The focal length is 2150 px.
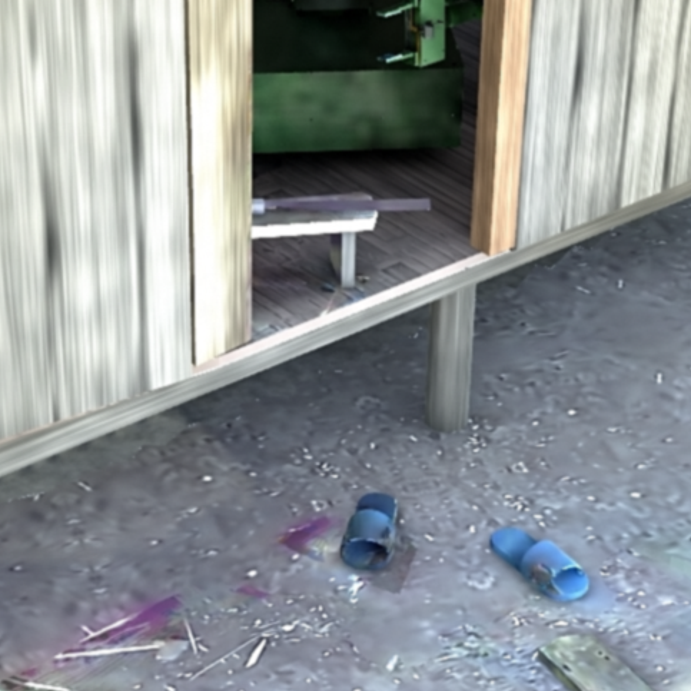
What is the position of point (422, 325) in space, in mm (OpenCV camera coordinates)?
(186, -48, 5158)

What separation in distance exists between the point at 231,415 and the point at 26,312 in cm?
113.1

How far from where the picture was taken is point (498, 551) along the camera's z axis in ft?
14.383

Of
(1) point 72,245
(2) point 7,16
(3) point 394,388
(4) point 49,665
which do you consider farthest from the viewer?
(3) point 394,388

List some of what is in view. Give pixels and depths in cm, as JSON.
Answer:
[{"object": "blue slipper", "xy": [560, 574], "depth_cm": 431.3}, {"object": "low wooden bench", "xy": [321, 219], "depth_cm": 420.4}]

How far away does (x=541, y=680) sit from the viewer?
13.337 feet

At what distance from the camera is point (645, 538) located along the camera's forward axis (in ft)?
14.600

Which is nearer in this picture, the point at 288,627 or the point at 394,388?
the point at 288,627

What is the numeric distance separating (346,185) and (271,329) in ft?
2.055

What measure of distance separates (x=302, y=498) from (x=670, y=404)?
3.004ft

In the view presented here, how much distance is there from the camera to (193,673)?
4.076m

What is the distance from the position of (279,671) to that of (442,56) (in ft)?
4.123

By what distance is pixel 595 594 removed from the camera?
428.9cm

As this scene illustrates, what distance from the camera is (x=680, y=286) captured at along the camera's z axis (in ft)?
17.516

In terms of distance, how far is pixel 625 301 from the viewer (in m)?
5.274

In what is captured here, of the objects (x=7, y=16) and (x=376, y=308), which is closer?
(x=7, y=16)

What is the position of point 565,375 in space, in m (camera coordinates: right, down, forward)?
(0.511, 0.070, 4.979)

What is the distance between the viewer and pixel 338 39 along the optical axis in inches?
186.66
